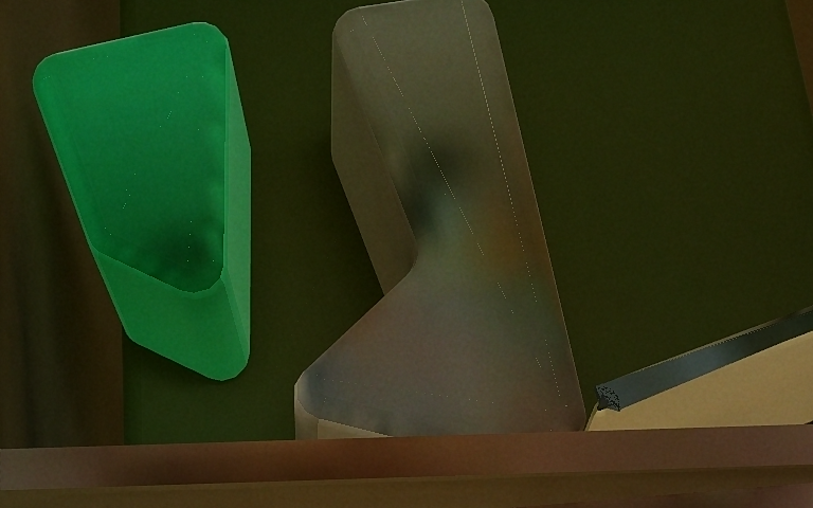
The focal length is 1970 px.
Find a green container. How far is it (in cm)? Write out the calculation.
Position in the image: (145, 153)
Opposite edges: (124, 38), (199, 373)
Span in the image = √((199 − 124)² + (373 − 38)²) = 343 px
Real span ≈ 6.0 cm
Depth = focal length × real span ÷ span in the image = 1970 × 6.0 ÷ 343 = 34.5 cm
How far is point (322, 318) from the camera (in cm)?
35.3
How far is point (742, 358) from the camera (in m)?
0.287
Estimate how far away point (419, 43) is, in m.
0.319
